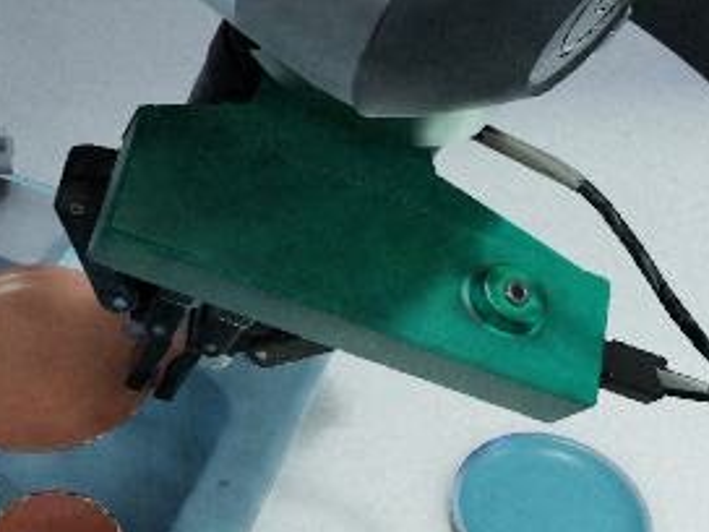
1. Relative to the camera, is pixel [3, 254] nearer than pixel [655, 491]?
Yep.
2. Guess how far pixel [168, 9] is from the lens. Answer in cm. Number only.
90.7
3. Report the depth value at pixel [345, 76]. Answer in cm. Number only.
21.5
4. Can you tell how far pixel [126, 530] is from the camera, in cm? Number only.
54.6
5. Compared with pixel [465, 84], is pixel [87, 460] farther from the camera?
Yep.
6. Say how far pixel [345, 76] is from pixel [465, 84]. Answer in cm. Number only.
2.1
